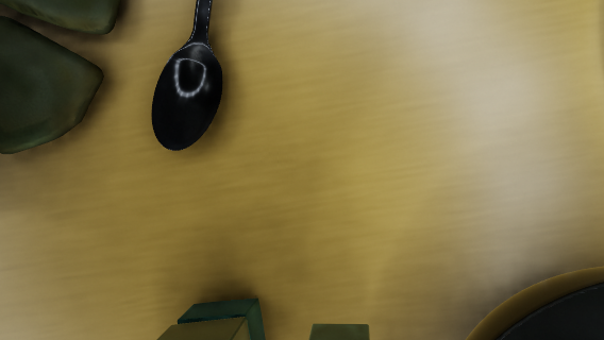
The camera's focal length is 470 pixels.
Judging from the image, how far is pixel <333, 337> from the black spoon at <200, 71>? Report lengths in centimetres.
15.0 cm.

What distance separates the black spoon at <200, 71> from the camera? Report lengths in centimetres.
23.9 cm.

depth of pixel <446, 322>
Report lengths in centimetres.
23.6 cm.

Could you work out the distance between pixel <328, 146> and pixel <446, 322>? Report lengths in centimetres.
11.1 cm.

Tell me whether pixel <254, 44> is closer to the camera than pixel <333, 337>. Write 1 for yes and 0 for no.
0

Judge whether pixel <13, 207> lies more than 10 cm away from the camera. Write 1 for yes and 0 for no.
1

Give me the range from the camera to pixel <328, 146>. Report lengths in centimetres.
23.5 cm.

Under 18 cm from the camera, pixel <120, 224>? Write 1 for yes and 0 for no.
0

